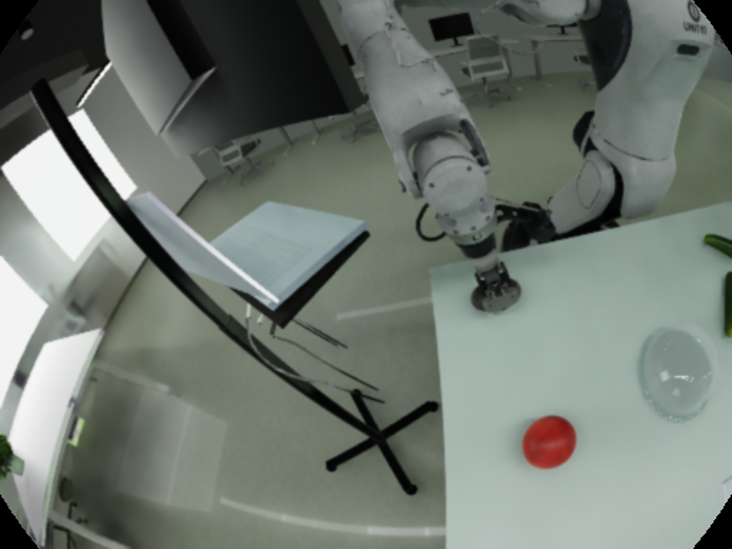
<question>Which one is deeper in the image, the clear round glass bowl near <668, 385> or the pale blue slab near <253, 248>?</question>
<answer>the pale blue slab</answer>
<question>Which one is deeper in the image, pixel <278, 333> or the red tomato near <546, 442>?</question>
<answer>pixel <278, 333></answer>
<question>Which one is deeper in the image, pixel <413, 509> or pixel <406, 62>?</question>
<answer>pixel <413, 509></answer>
